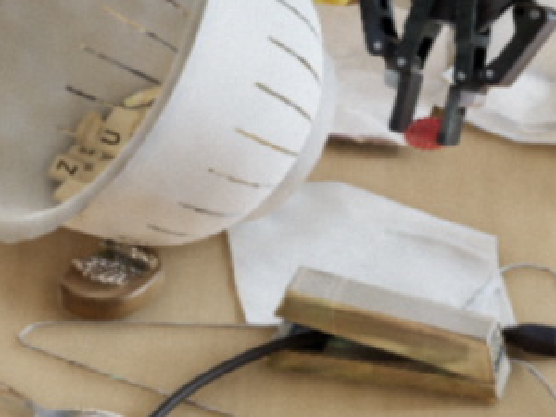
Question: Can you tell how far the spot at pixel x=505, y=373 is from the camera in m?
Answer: 1.54

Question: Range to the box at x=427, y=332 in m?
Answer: 1.52

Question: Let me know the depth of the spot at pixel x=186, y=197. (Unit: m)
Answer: 1.57

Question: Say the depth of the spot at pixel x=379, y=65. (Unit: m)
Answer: 1.86

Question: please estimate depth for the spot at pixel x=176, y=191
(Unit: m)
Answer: 1.56

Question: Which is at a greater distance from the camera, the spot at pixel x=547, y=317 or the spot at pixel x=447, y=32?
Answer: spot at pixel x=447, y=32

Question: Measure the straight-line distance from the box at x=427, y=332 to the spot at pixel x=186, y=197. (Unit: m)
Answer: 0.17

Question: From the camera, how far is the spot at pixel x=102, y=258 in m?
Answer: 1.61

